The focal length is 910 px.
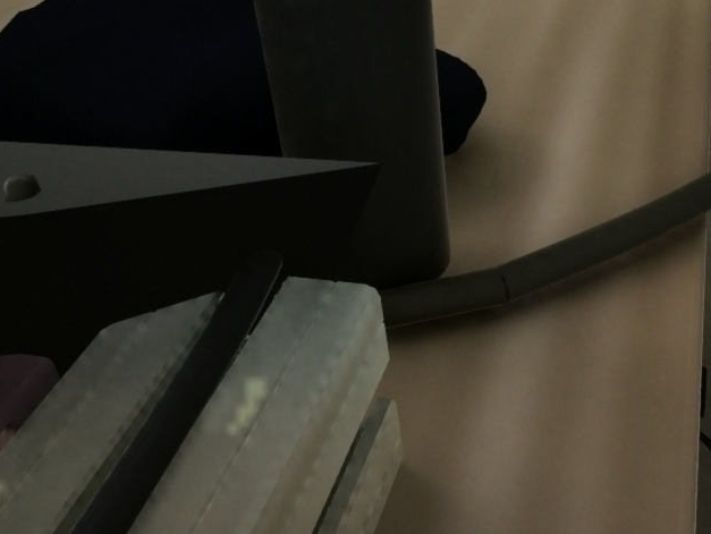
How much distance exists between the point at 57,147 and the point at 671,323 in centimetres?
11.5

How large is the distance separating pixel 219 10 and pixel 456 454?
0.476 feet

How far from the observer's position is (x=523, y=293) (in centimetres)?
17.9

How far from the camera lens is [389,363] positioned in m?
0.174

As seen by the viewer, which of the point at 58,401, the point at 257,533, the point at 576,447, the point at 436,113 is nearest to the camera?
the point at 257,533

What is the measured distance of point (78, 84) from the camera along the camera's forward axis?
0.228 m

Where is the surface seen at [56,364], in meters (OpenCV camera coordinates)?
(-0.044, 0.014, 0.135)

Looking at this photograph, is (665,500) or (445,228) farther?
(445,228)

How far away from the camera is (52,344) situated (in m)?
0.132

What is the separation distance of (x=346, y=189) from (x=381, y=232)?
1.73 inches

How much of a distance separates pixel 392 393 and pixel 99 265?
0.064 metres

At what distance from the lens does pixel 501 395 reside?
0.163 m

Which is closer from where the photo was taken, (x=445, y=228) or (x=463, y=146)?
(x=445, y=228)

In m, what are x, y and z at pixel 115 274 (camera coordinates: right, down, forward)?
(-0.033, 0.001, 0.127)

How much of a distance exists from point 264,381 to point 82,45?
0.492 feet

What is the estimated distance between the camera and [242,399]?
116 millimetres

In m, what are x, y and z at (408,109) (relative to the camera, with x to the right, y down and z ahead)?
(0.010, -0.028, 0.163)

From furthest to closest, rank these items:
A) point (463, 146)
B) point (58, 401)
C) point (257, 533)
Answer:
point (463, 146) > point (58, 401) > point (257, 533)

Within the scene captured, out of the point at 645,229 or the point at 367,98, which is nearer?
the point at 367,98

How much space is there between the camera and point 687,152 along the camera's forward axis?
0.728ft

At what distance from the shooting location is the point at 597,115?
24.3 cm

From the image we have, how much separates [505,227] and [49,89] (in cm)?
11.7

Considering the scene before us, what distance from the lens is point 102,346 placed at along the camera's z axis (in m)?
0.129
